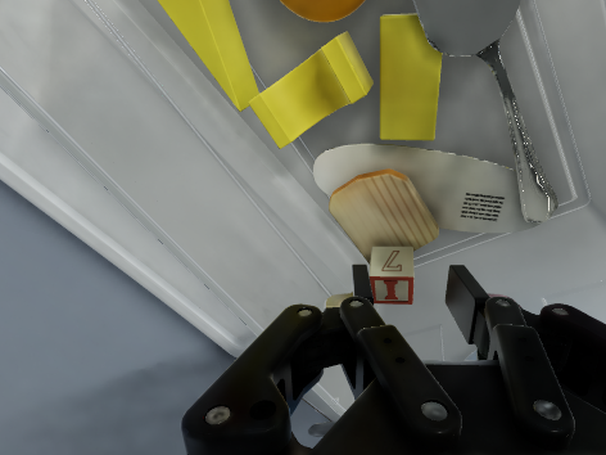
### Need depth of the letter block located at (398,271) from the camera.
22.8cm

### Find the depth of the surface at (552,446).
6.2cm

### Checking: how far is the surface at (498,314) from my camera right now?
11.1cm

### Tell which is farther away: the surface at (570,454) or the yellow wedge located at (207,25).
The yellow wedge located at (207,25)

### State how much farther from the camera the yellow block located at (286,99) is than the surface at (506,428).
14.1cm

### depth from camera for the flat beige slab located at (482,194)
21.5cm

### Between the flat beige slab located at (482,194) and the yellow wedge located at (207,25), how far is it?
17.9cm

